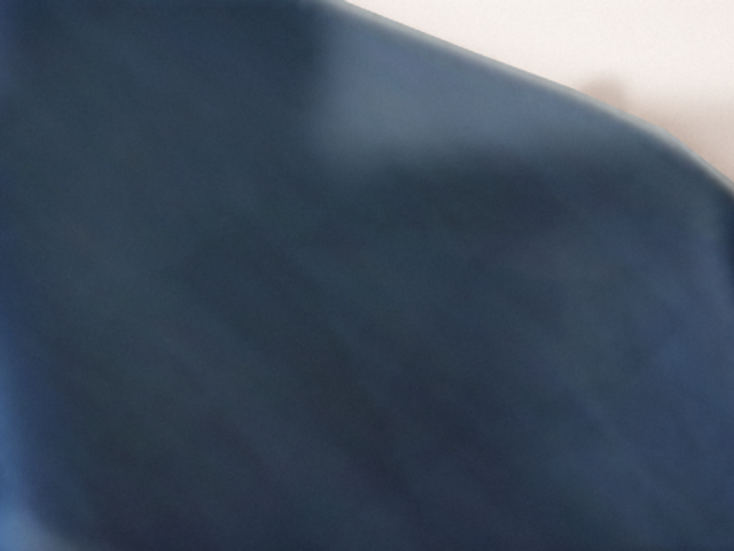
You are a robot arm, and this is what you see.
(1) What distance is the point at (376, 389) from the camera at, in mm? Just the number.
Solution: 80
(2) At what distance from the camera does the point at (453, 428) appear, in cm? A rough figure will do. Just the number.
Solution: 8
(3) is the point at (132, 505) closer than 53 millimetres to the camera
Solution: No.
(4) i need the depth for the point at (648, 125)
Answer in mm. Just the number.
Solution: 97
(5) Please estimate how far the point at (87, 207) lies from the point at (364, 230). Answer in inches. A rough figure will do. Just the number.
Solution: 1
